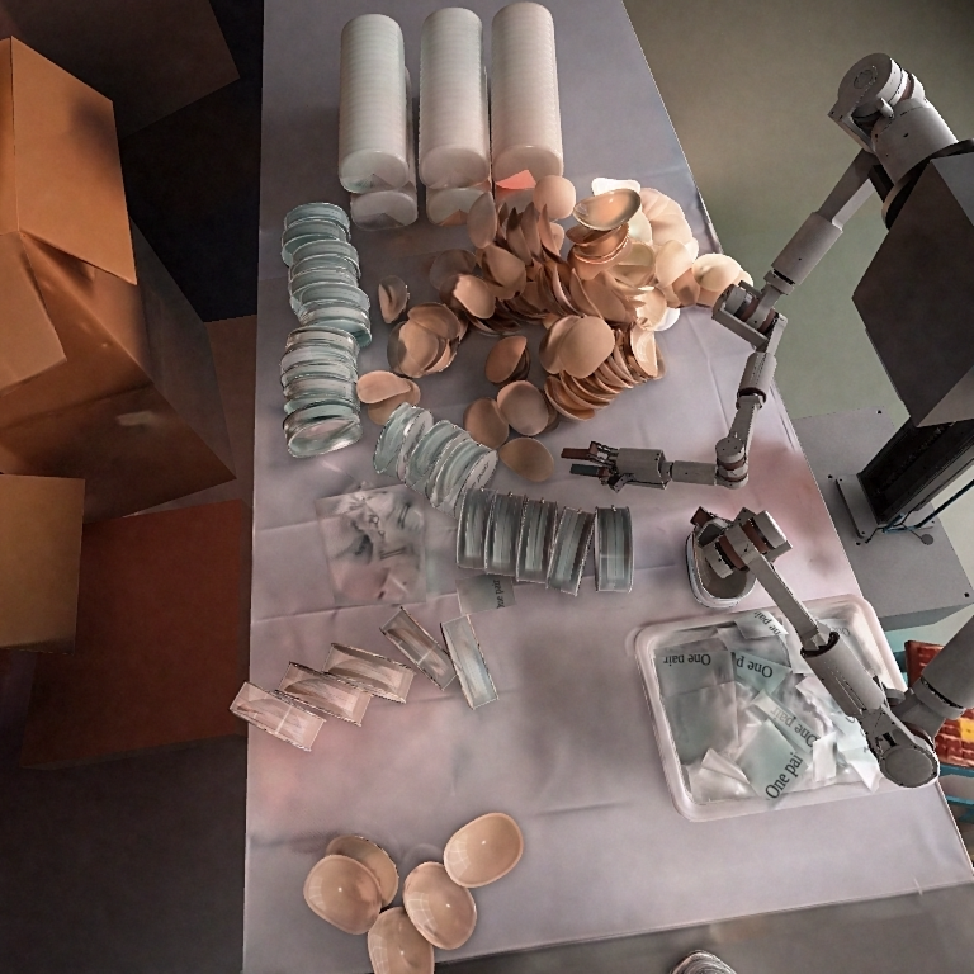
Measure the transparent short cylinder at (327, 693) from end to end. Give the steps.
Real span ≈ 15.5 cm
Opposite edges: (284, 676), (366, 709)
Apparent span = sqrt((366 - 284)^2 + (709 - 676)^2) = 88 px
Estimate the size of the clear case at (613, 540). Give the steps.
Real span ≈ 15.5 cm
Opposite edges: (613, 507), (613, 590)
Apparent span = 590 - 507 = 83 px
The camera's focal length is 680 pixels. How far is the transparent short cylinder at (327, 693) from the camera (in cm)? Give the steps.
Depth = focal length * real span / apparent span = 680 * 15.5 / 88 = 119.8 cm
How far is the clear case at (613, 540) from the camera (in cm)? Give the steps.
Depth = focal length * real span / apparent span = 680 * 15.5 / 83 = 127.0 cm
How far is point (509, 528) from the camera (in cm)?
125.8
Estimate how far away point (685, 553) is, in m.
1.318
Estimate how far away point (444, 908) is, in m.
1.089
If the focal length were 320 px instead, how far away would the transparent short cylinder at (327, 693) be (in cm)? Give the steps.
Depth = focal length * real span / apparent span = 320 * 15.5 / 88 = 56.4 cm
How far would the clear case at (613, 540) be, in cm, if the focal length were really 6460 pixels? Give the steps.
Depth = focal length * real span / apparent span = 6460 * 15.5 / 83 = 1206.4 cm
